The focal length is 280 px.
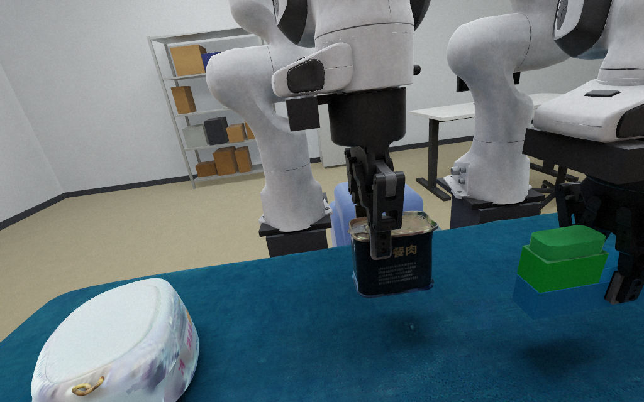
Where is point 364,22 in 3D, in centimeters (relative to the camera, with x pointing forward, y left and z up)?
(21.7, -3.2, 13.6)

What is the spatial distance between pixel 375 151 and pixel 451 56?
0.471m

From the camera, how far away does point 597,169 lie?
8.37 inches

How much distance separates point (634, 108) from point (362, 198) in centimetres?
20.3

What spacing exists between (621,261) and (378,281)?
0.746ft

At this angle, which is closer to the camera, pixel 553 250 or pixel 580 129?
pixel 580 129

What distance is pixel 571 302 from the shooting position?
0.288m

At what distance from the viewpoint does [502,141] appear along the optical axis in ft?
2.032

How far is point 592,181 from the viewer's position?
28.4cm

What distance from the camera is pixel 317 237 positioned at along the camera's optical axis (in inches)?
26.13

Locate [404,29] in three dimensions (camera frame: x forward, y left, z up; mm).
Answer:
(227, -66, 137)

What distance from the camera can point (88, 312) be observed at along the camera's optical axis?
33.2cm

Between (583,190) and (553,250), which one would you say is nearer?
(553,250)

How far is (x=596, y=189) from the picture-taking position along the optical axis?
0.282m

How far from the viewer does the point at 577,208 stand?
31.7cm

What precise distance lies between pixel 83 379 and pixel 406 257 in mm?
329
